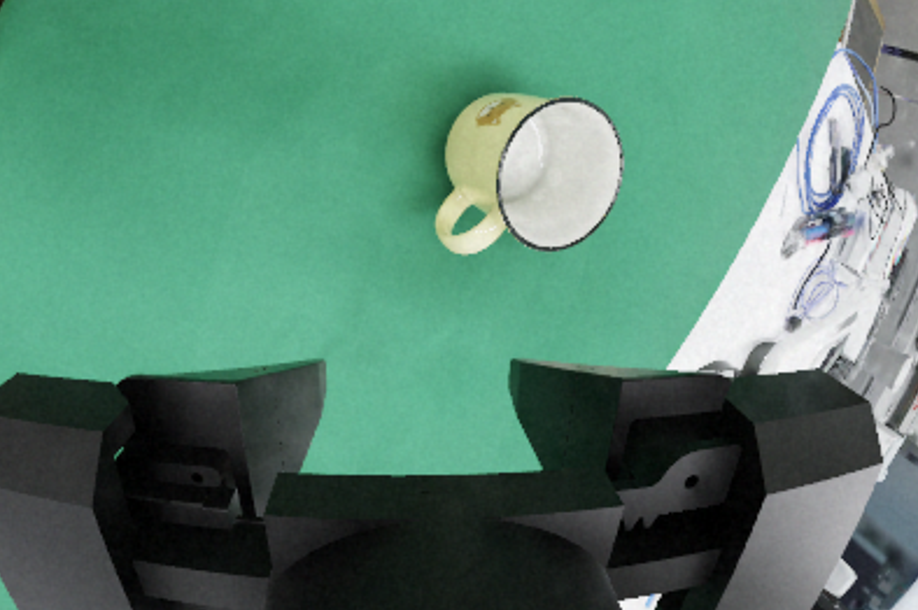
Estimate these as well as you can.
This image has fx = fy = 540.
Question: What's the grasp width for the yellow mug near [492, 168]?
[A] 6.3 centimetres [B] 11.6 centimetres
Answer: [B]

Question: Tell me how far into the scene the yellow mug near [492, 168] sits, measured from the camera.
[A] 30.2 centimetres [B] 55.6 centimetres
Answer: [A]

